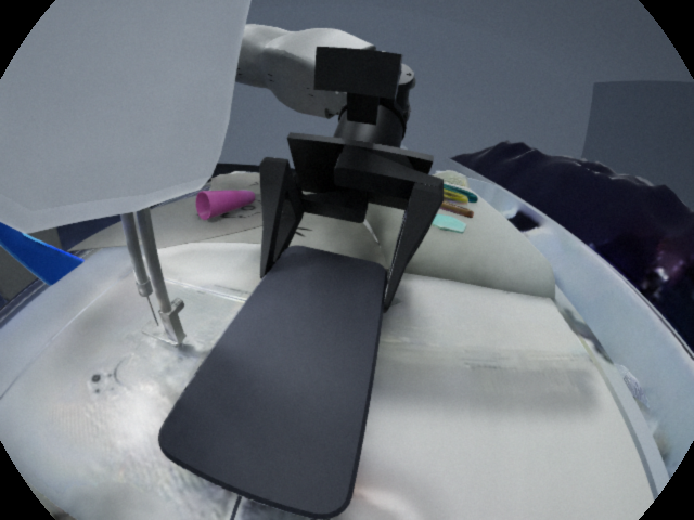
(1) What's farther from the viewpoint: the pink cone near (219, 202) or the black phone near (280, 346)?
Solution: The pink cone is the more distant one.
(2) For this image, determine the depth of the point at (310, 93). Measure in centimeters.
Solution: 25.2 centimeters from the camera.
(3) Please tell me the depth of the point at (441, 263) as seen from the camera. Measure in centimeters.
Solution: Around 25.1 centimeters.
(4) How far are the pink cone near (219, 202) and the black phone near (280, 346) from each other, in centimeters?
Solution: The distance is about 24.8 centimeters.
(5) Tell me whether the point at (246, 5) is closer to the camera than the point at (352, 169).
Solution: Yes.
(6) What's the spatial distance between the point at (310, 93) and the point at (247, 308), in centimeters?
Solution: approx 23.8 centimeters
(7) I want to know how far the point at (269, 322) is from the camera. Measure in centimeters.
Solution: The camera is 12.8 centimeters from the point at (269, 322).
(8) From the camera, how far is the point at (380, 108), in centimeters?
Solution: It's about 19.2 centimeters away.
